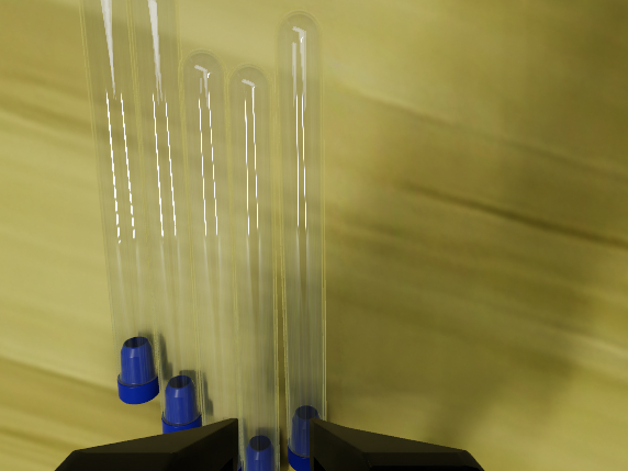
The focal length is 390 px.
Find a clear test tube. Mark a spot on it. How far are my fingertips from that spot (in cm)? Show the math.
Where the fingertips would meet: at (273, 437), depth ~ 13.3 cm
Clear test tube: at (300, 288), depth ~ 13.3 cm
Ahead = object depth - fingertip depth = 13.3 - 13.3 = 0.0 cm
Right of the fingertips ~ 0.9 cm
Down from the fingertips ~ -5.1 cm
Total distance = sqrt(ahead**2 + right**2 + down**2) = sqrt(0.0**2 + 0.9**2 + (-5.1)**2) = 5.2 cm
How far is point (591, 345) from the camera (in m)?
0.149
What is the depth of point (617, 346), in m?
0.149
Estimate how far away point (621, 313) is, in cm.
14.5
